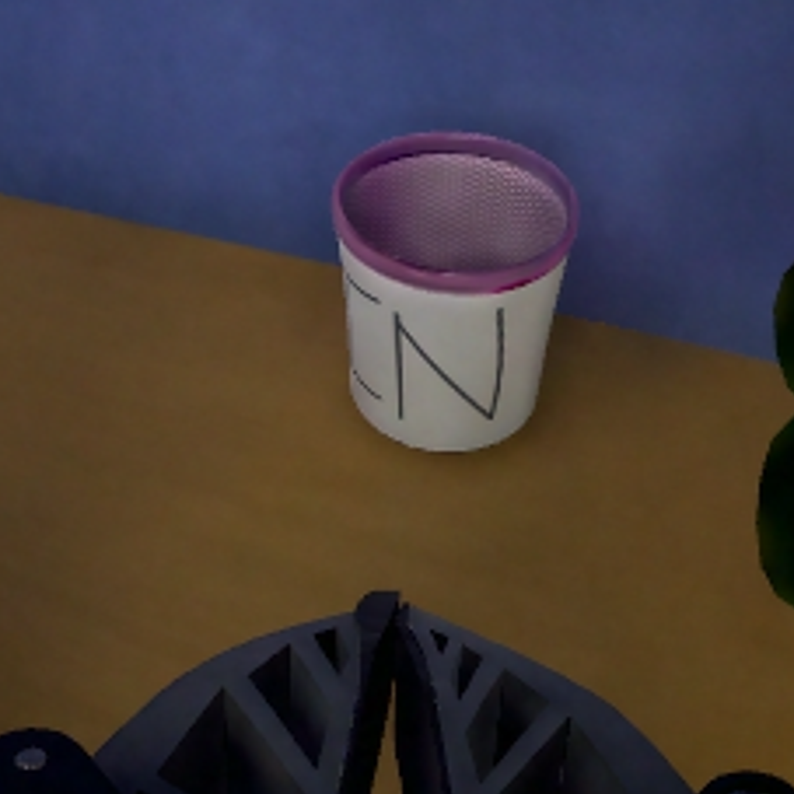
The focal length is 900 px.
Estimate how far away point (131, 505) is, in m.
0.331
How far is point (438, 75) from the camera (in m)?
0.359
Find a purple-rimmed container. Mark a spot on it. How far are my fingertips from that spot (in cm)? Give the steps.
Where the fingertips would meet: pixel (395, 671), depth ≈ 11.5 cm
Purple-rimmed container: pixel (442, 239), depth ≈ 37.9 cm
Forward = object depth - fingertip depth = 37.9 - 11.5 = 26.4 cm
Right of the fingertips ≈ 1.4 cm
Down from the fingertips ≈ -8.2 cm
Total distance = sqrt(forward^2 + right^2 + down^2) = sqrt(26.4^2 + 1.4^2 + (-8.2)^2) = 27.7 cm
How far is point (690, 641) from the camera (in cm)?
29.3
